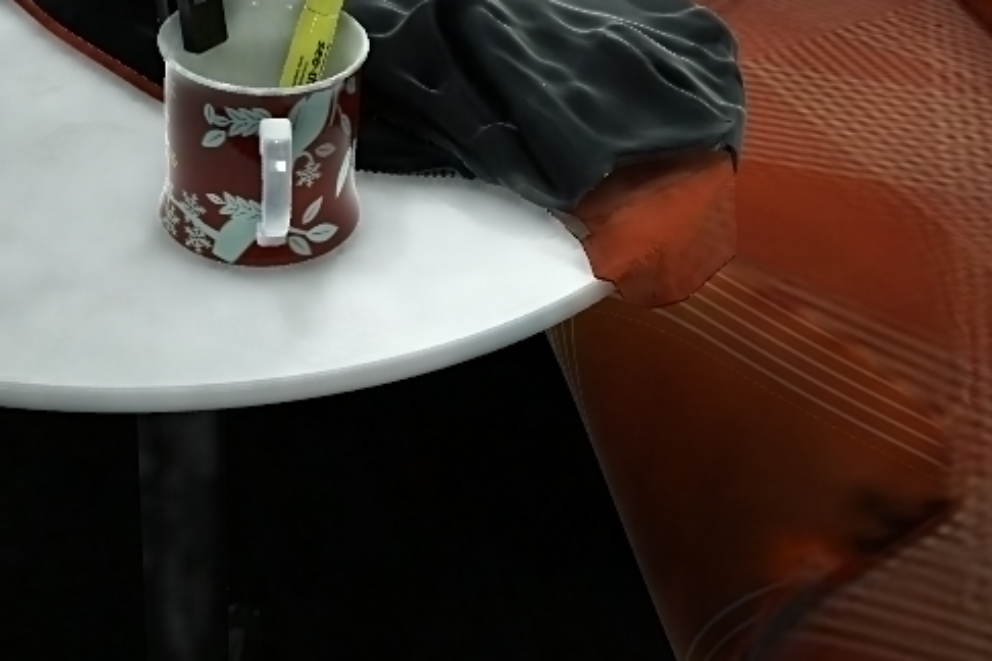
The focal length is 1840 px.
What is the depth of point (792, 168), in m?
1.452
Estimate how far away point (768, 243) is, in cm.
135.8
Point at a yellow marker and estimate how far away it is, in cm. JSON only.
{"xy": [315, 29], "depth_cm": 82.4}
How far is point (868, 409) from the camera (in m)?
1.199
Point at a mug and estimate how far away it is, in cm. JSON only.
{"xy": [260, 182], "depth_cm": 79.5}
